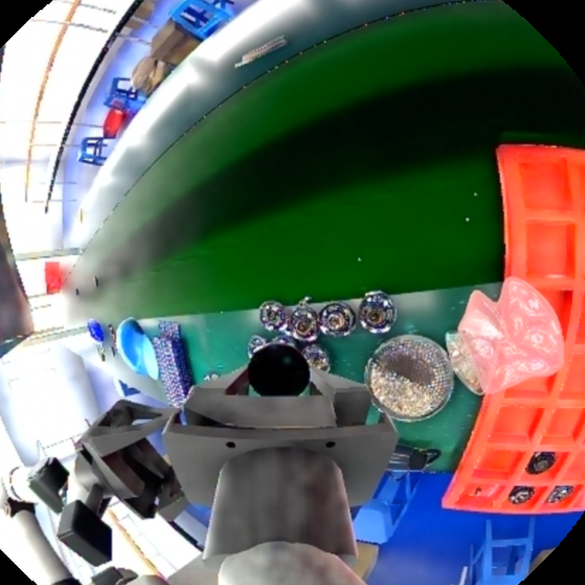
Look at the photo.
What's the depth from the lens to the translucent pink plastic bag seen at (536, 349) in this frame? 0.158 metres
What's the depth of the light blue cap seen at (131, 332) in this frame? 0.679 metres
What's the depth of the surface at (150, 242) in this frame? 0.603 metres
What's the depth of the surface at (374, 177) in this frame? 0.293 metres
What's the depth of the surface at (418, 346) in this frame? 0.288 metres
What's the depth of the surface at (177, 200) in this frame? 0.513 metres
